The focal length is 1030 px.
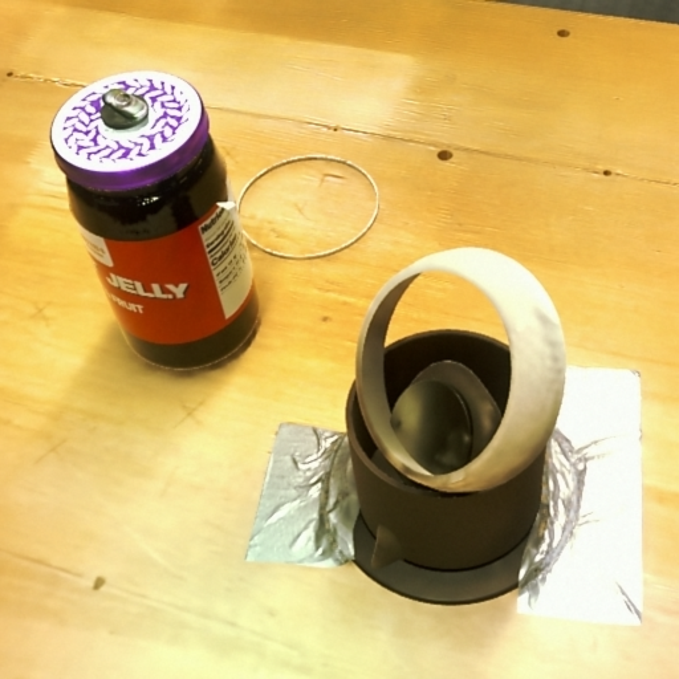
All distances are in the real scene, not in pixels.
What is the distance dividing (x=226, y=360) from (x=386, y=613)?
15.5cm

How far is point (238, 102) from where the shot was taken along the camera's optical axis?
635 mm

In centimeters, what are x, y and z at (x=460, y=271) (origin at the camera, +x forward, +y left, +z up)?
(35.4, -4.2, 2.4)

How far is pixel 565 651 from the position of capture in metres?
0.405

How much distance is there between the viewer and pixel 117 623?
43.0 centimetres

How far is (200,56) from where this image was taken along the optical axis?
668 millimetres

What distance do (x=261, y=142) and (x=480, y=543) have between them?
29.9cm

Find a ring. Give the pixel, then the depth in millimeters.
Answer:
(456, 429), 376 millimeters

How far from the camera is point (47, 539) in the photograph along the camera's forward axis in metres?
0.459

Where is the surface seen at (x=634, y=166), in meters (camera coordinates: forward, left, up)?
(0.567, -0.163, 0.095)

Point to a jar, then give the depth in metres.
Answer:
(163,259), 0.442 metres

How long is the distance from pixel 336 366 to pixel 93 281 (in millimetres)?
147

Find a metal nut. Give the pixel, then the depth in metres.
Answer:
(121, 101), 0.426 metres

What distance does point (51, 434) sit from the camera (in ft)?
1.620

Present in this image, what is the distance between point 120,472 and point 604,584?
0.723 feet

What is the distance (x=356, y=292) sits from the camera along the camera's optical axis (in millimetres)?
530

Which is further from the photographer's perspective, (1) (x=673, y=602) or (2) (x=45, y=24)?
(2) (x=45, y=24)

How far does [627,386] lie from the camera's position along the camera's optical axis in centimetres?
47.8

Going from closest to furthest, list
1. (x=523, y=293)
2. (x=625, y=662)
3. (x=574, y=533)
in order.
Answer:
(x=523, y=293) → (x=625, y=662) → (x=574, y=533)

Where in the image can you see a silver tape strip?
(606,516)

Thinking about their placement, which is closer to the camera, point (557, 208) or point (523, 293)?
point (523, 293)
